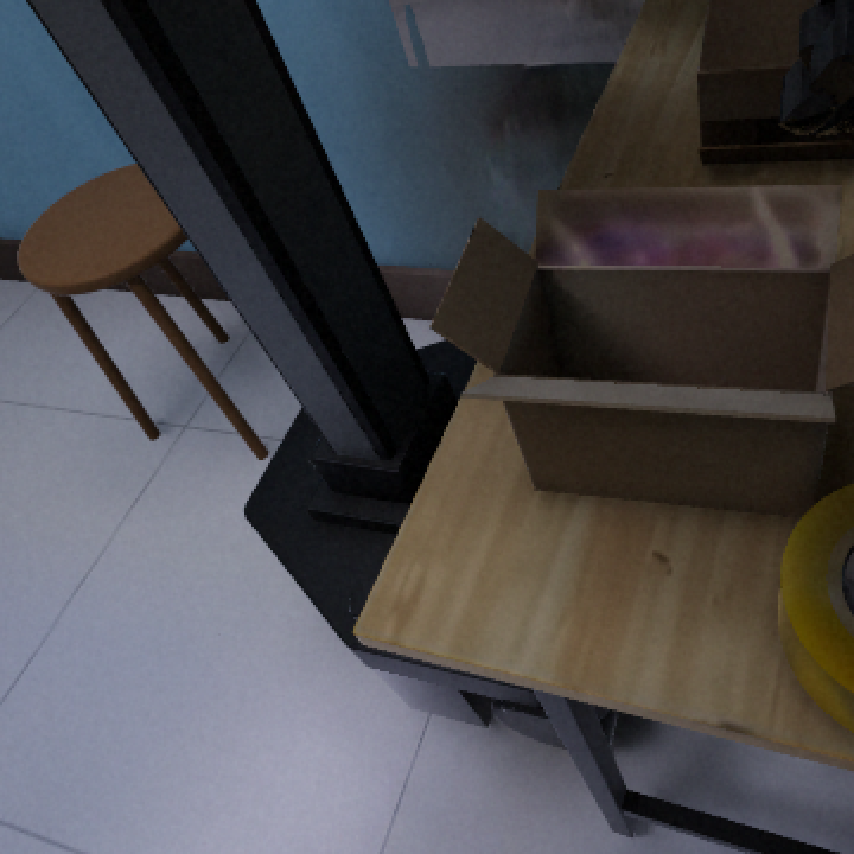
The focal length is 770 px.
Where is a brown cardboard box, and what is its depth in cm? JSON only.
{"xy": [615, 302], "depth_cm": 49.0}
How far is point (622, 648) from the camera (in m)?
0.438
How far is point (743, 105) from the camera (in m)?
0.636
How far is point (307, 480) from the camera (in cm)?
117.2
